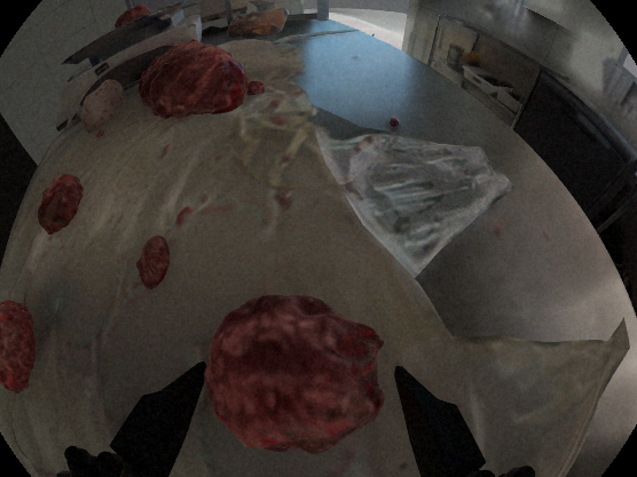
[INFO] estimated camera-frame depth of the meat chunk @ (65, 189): 16.0 cm
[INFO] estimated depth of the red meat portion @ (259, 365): 8.0 cm
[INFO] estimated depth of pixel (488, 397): 9.4 cm
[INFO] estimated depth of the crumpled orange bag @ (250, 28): 43.8 cm
